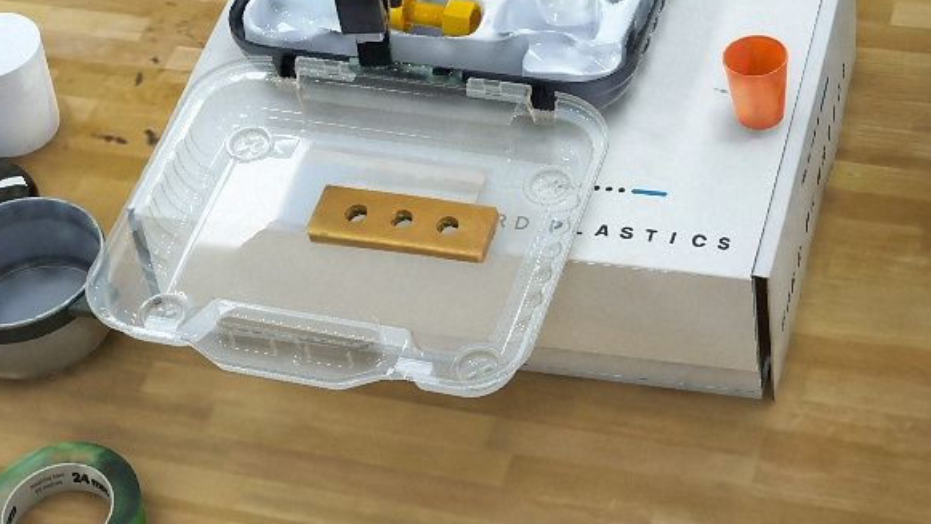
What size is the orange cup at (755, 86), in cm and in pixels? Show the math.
True span ≈ 6.0 cm
Endpoints: (755, 35), (755, 129)
Span in the image = 129 − 35 = 94 px
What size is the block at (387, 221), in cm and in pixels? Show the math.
True span ≈ 11.8 cm
Endpoints: (312, 212), (493, 235)
Span in the image = √((493 − 312)² + (235 − 212)²) = 182 px
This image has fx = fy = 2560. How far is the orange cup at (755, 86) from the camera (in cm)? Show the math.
Distance from the camera = focal length × true span ÷ span in the image = 2560 × 6.0 ÷ 94 = 163.4 cm
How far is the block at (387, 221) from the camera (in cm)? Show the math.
Distance from the camera = focal length × true span ÷ span in the image = 2560 × 11.8 ÷ 182 = 166.0 cm
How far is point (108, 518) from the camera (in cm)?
159.5
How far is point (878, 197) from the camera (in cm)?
172.5
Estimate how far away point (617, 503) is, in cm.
156.8
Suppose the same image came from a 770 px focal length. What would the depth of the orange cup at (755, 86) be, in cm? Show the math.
Distance from the camera = focal length × true span ÷ span in the image = 770 × 6.0 ÷ 94 = 49.1 cm
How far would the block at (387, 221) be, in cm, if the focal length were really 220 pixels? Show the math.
Distance from the camera = focal length × true span ÷ span in the image = 220 × 11.8 ÷ 182 = 14.3 cm
